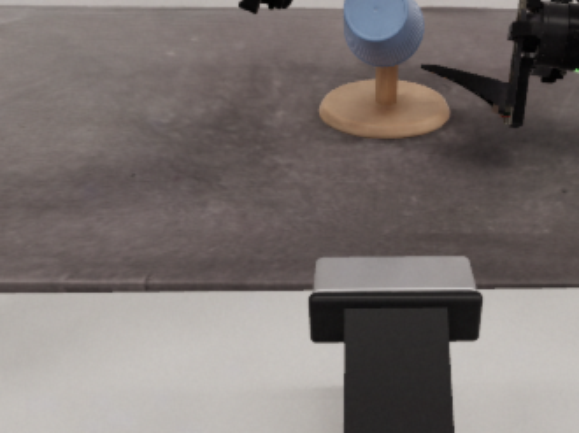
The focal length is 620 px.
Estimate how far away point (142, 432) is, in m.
0.32
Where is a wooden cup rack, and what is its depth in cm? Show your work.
Position in the image: (353, 113)
Endpoints: (321, 101), (445, 101)
Size in the image = 445 − 321 = 124 px
Actual size ≈ 14.0 cm
Distance = focal length × actual size ÷ size in the image = 620 × 14.0 ÷ 124 = 70.0 cm
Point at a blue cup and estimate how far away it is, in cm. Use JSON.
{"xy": [376, 28], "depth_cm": 52.5}
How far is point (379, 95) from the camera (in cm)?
68.3
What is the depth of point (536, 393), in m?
0.35
